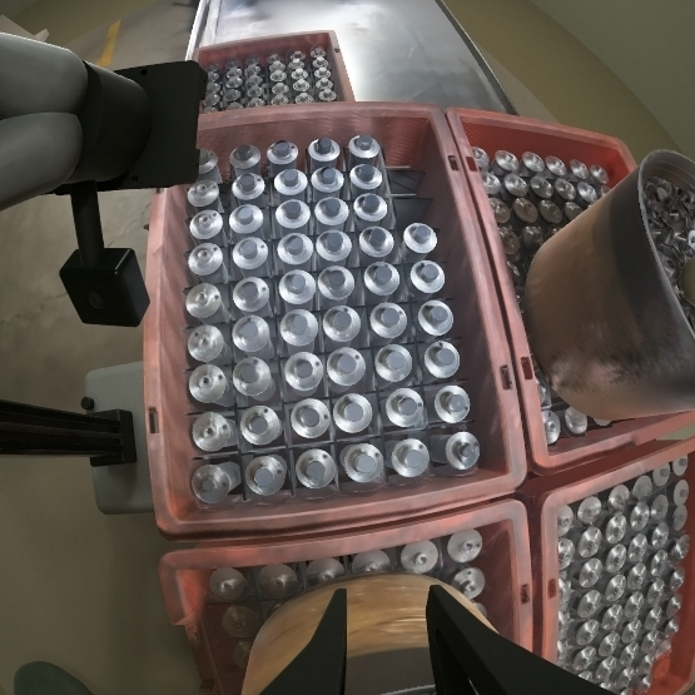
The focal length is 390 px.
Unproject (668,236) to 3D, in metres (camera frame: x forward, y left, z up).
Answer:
(0.221, -0.245, 0.089)

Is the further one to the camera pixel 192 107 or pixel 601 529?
pixel 601 529

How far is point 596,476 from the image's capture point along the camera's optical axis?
293 mm

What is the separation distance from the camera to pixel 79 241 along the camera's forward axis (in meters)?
0.16

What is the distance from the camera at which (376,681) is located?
130 mm

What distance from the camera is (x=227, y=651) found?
0.29 meters

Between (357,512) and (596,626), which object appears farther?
(596,626)

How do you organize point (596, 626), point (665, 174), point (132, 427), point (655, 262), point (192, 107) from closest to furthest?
point (192, 107) → point (655, 262) → point (665, 174) → point (596, 626) → point (132, 427)

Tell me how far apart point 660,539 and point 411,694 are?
0.40 metres

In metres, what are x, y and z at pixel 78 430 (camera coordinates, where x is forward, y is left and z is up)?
(0.739, 0.622, -0.184)

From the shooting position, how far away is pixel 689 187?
24.8 cm

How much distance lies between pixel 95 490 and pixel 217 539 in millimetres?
1048

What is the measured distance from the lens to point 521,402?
0.30m

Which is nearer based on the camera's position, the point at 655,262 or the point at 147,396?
the point at 655,262

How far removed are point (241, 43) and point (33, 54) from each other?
747mm

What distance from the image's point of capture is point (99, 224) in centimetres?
16.0

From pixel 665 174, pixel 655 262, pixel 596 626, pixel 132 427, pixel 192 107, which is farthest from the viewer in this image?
pixel 132 427

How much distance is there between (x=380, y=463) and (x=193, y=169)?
0.837 feet

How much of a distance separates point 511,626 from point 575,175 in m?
0.54

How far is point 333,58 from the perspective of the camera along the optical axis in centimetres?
61.5

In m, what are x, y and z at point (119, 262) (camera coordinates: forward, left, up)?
(0.169, 0.113, 0.044)

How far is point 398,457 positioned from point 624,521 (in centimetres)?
27.1

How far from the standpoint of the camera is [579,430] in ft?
1.11
